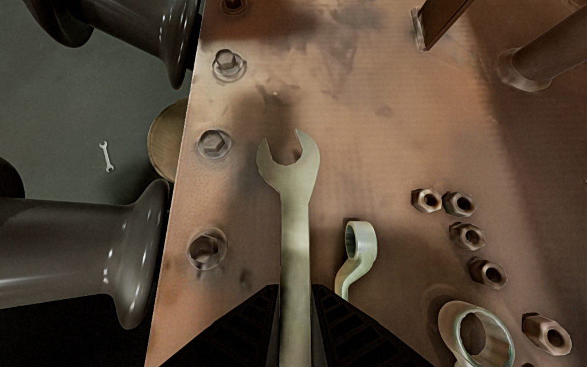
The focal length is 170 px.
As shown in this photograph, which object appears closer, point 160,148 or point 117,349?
point 117,349

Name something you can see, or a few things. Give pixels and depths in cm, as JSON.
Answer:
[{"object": "silver open end wrench", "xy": [293, 300], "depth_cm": 6.4}, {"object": "flange bolt", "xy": [215, 138], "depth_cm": 12.1}, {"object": "hex nut", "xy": [478, 239], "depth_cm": 10.3}, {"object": "silver double ring wrench", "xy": [498, 356], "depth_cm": 8.2}]

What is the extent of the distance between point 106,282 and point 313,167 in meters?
0.18

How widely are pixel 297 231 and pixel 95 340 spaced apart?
0.66m

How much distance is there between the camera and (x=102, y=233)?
130 mm

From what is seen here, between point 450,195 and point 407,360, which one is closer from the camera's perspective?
point 407,360

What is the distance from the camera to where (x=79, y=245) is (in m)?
0.12

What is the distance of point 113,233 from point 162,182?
0.05 meters

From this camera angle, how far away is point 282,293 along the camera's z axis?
6.5cm

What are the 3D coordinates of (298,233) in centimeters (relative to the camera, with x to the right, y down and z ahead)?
(0.2, 2.0, 7.0)

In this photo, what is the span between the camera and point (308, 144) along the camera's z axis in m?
0.08

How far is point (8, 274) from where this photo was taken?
0.338 ft

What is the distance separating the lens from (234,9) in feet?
0.52

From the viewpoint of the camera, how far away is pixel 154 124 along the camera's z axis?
51.6cm

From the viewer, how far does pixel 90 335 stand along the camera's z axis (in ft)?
1.33

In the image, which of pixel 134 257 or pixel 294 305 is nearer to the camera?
pixel 294 305

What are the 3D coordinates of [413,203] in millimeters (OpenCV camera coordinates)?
(78, 13, 114)

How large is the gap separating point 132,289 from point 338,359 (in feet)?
0.48
